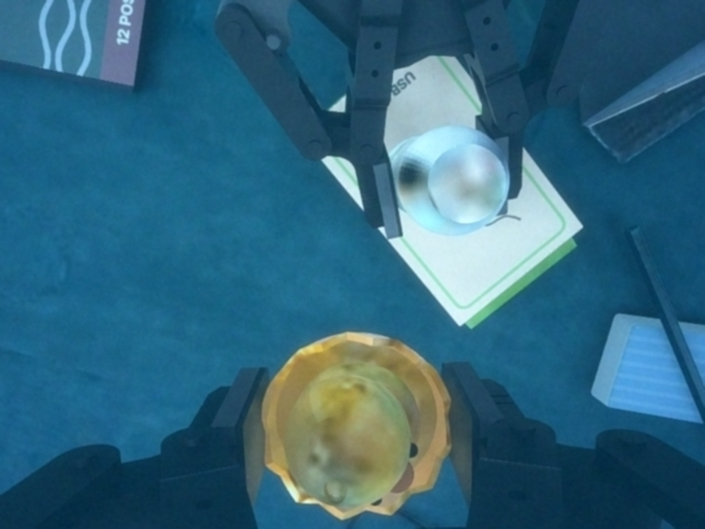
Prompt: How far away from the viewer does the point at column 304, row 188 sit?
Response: About 33 cm from the camera.

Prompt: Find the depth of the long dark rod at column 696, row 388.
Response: The long dark rod at column 696, row 388 sits about 33 cm away.

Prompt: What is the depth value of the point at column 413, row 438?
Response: Approximately 14 cm.

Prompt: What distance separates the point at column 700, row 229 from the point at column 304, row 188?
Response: Best guess: 23 cm.

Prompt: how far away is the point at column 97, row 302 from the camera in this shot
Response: Maybe 34 cm.

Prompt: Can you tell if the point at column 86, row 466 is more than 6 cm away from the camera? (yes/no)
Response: yes

